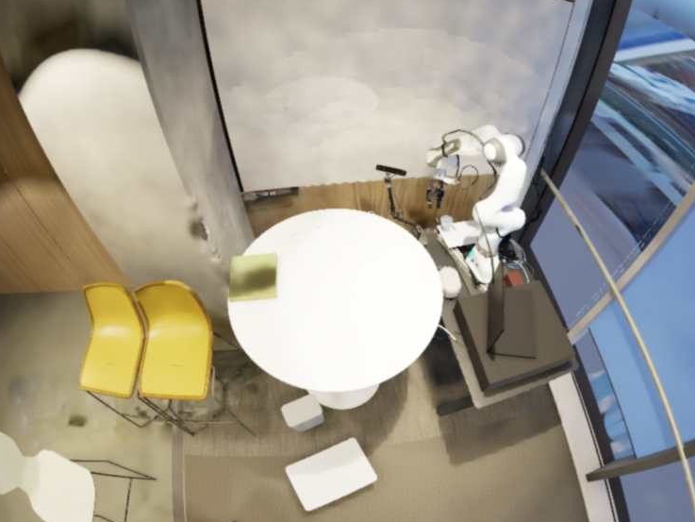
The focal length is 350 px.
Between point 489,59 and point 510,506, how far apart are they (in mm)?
2631

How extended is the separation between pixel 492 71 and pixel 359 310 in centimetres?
140.3

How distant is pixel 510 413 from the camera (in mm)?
2018

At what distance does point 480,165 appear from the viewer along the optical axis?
206.0 centimetres

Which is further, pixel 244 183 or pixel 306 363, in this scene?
pixel 244 183

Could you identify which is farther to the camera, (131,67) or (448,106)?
(448,106)

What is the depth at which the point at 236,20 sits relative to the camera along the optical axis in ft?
4.031

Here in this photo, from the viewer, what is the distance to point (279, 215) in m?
2.248

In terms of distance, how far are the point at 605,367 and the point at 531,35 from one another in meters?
2.032

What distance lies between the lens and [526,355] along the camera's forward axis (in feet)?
4.386

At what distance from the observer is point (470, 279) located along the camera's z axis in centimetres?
174.4

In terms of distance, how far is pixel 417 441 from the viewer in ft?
6.463

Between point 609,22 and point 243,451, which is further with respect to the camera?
point 243,451

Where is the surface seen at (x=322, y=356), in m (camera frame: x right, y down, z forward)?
(-0.096, 0.352, 1.249)

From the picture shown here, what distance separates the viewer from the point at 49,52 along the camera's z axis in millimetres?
674

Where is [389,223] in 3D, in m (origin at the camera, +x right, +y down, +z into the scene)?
(0.205, -0.183, 1.662)

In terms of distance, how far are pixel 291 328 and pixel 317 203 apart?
107.7 cm
